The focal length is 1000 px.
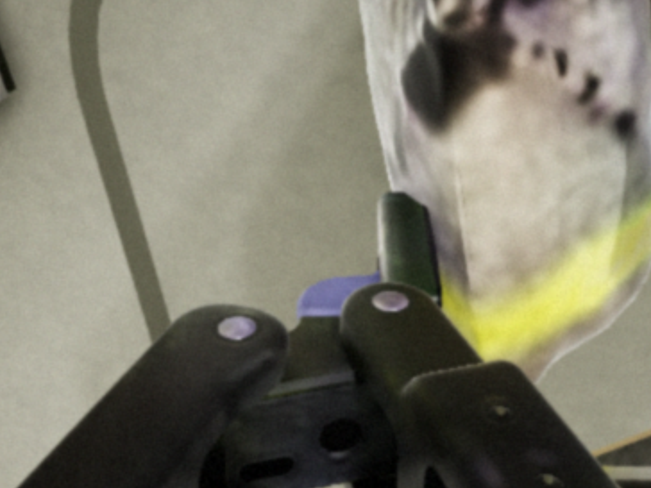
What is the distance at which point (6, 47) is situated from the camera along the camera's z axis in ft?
1.011

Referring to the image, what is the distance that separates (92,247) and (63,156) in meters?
0.033

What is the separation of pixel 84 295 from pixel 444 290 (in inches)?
8.46

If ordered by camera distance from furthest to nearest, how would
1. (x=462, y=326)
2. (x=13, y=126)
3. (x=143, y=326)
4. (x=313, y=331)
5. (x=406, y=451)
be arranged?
1. (x=143, y=326)
2. (x=13, y=126)
3. (x=462, y=326)
4. (x=313, y=331)
5. (x=406, y=451)

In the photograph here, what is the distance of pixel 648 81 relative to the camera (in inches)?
5.79

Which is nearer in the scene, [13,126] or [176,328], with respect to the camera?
[176,328]

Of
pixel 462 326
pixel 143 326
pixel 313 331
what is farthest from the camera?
pixel 143 326

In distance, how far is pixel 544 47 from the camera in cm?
13.7

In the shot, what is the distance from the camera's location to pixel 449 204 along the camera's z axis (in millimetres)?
146

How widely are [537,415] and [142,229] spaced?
5.9 centimetres

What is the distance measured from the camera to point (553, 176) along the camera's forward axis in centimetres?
14.5

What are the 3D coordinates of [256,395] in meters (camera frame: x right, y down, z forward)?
(-0.007, 0.017, 0.111)

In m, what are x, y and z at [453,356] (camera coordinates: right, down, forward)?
(0.014, 0.012, 0.109)

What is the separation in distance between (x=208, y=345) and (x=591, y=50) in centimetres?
6.9

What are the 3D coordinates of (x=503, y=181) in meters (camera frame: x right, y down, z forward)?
(0.025, -0.009, 0.142)

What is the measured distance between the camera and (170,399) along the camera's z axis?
0.103m

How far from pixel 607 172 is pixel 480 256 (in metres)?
0.023

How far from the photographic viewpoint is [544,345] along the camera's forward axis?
0.160m

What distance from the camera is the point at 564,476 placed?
3.34 inches

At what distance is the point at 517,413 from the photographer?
0.302 ft

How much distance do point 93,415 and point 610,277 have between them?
3.62 inches

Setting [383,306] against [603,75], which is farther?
[603,75]

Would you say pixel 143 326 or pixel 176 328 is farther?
pixel 143 326
